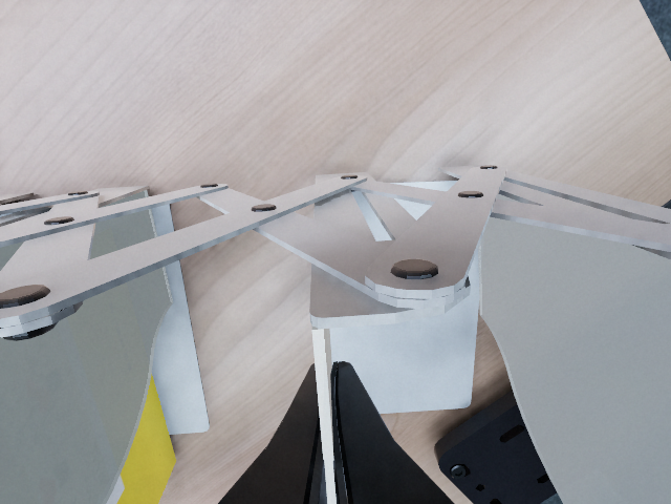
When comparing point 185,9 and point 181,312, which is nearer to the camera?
point 185,9

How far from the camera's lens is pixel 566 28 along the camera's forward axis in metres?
0.18

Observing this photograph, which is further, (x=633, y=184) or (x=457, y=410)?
(x=457, y=410)

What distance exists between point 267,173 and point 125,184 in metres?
0.07

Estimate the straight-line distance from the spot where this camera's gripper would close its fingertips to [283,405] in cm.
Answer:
15.5

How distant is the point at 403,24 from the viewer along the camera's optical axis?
181mm

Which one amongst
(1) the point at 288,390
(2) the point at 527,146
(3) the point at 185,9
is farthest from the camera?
(1) the point at 288,390

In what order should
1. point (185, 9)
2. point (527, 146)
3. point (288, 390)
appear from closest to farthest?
1. point (185, 9)
2. point (527, 146)
3. point (288, 390)

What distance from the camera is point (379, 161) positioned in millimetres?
198

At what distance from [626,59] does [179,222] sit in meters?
0.23

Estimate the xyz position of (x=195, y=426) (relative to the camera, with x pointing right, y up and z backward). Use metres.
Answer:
(-0.082, -0.102, -0.236)

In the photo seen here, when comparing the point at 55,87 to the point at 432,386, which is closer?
the point at 55,87

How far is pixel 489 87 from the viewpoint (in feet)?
0.62

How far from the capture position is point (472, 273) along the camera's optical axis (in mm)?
214

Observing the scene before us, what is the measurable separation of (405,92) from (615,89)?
102mm

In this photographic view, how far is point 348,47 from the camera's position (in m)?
0.18

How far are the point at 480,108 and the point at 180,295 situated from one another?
17.6 cm

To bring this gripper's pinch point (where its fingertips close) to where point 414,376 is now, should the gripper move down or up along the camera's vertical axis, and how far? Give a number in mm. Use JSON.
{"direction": "down", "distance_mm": 39}

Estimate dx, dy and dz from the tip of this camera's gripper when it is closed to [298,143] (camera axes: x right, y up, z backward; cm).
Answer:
(-1.6, 8.4, -9.8)

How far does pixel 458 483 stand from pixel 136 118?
0.26 m

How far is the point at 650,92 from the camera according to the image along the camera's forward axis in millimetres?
195

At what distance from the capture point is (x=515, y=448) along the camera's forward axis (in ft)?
0.75

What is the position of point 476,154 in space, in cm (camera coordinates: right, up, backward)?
(7.0, 4.8, -20.0)

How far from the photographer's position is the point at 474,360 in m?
0.23

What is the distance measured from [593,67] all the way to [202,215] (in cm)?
20.0

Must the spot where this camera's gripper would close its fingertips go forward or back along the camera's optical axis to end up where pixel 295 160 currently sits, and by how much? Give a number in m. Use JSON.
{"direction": "forward", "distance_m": 0.100}

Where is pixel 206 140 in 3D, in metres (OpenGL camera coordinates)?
(-0.061, 0.053, -0.192)
